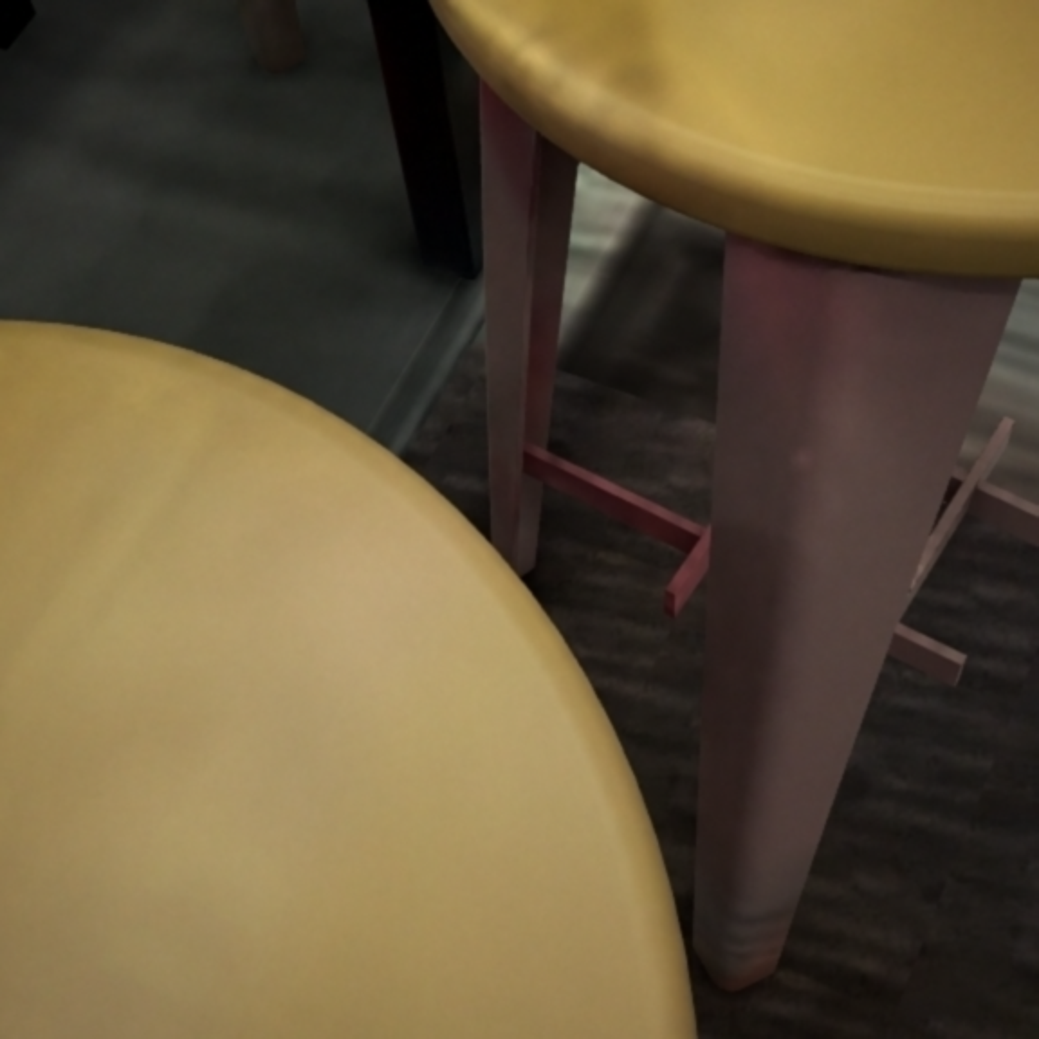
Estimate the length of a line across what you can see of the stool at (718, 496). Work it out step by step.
Actual size: about 27.2 cm
Endpoints: (490, 496), (1015, 496)
Size in pixels = 1015 - 490 = 525 px
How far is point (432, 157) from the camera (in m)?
1.053
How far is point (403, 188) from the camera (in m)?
1.220
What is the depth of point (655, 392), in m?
1.085
